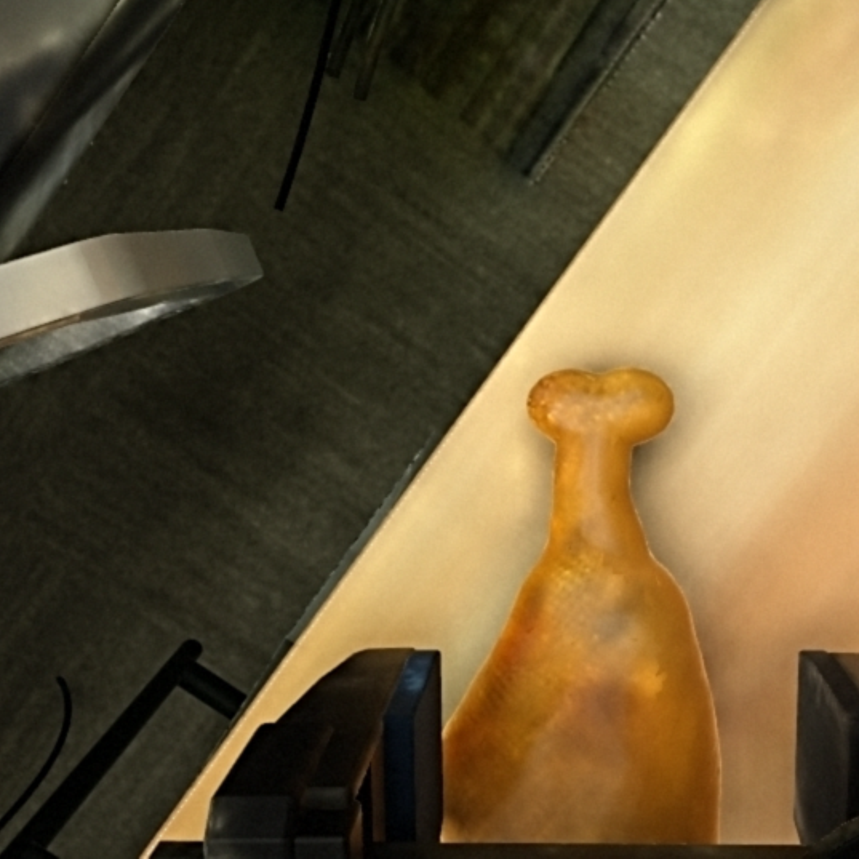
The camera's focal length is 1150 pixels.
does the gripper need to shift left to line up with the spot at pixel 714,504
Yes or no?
no
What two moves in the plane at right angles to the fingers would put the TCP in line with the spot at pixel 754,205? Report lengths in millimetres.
That's 22 mm right and 71 mm up.
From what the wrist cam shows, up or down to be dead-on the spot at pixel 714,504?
Up, in the image.
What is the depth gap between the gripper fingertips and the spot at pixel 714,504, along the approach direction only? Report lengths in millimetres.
About 28 mm, forward only.
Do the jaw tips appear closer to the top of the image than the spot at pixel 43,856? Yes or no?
Yes.
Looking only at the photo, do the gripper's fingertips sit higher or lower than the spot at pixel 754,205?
In the photo, the gripper's fingertips appear lower than the spot at pixel 754,205.
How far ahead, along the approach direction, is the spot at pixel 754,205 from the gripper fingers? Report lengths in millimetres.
Roughly 28 mm ahead of the tips.
